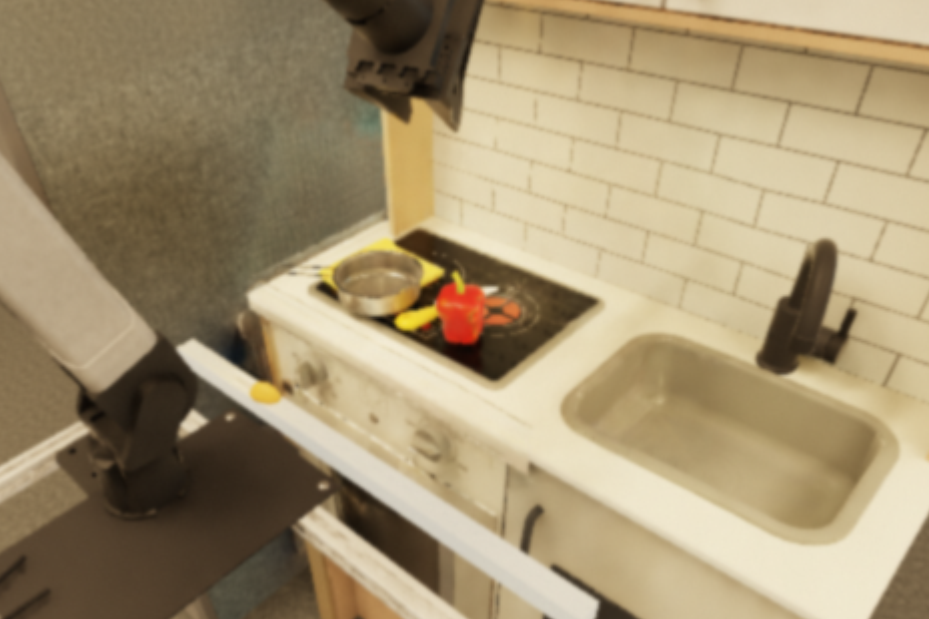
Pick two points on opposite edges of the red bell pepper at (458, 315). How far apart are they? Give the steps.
Physical size ≈ 6.2 cm
Edges: (456, 342), (462, 281)
Apparent size = √((462 − 456)² + (342 − 281)²) = 61 px
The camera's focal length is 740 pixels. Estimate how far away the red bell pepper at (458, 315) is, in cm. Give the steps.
Distance = focal length × physical size / apparent size = 740 × 6.2 / 61 = 75.2 cm
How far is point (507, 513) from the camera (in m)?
0.719
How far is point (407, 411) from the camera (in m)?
0.755
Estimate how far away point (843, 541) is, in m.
0.545
